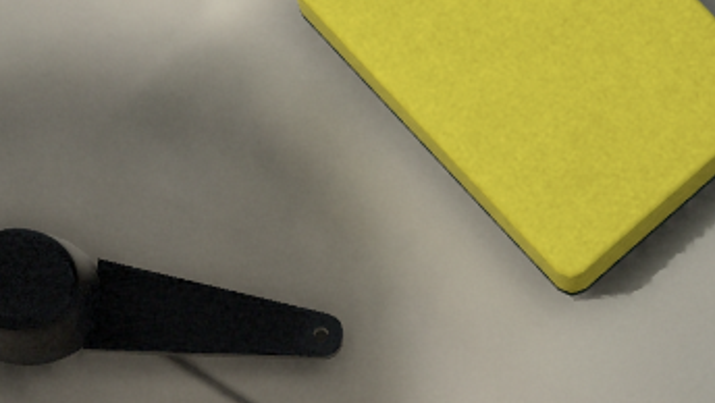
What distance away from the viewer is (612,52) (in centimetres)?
130.7

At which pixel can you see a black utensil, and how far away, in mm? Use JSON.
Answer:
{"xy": [23, 316], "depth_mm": 1300}

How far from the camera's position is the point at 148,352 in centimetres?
131.6

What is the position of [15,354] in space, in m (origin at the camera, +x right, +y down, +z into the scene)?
(-0.086, 0.039, 1.314)

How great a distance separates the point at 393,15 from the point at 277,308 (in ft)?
0.261

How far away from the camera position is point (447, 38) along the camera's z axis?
51.61 inches

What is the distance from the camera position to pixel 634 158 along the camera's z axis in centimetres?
129.9

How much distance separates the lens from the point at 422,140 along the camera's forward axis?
1319mm

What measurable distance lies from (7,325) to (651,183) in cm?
16.5

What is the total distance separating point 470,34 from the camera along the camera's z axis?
1311 mm

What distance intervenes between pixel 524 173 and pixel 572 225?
0.059ft

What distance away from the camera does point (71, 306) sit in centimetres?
130.3

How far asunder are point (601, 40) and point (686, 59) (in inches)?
0.86

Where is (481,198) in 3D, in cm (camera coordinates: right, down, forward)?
(3.1, -0.1, 130.8)

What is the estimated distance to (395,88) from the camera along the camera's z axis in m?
1.308
